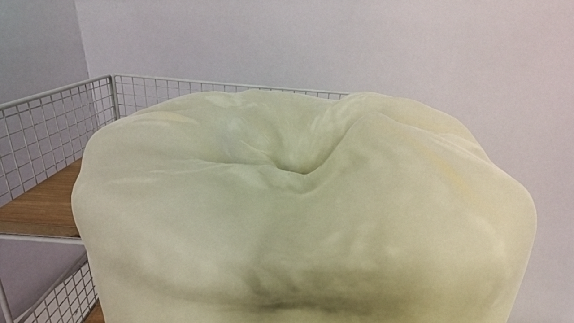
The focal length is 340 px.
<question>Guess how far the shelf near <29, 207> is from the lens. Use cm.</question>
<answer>23.9 cm</answer>
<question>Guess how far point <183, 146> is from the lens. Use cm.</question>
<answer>9.1 cm</answer>
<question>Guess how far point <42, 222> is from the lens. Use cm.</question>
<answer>22.4 cm</answer>
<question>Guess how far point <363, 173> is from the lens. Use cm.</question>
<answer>7.3 cm</answer>
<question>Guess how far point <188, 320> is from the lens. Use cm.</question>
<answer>6.3 cm</answer>
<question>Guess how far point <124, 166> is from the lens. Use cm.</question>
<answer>7.6 cm</answer>
